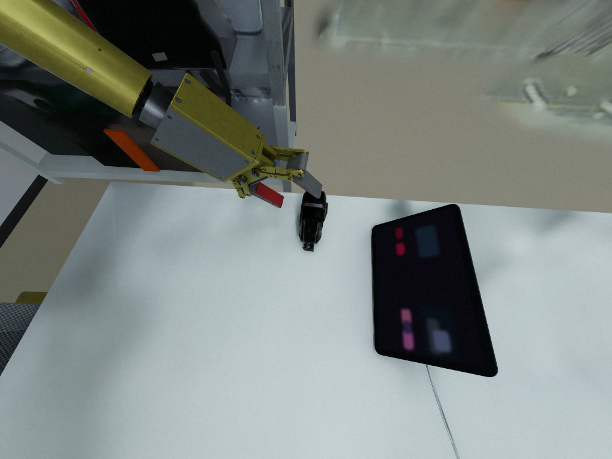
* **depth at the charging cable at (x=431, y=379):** 0.270 m
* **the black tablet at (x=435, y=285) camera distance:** 0.297 m
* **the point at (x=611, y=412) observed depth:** 0.307 m
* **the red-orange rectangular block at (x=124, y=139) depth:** 1.020 m
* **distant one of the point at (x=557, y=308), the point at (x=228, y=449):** the point at (x=557, y=308)
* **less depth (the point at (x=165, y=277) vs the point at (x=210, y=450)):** the point at (x=210, y=450)
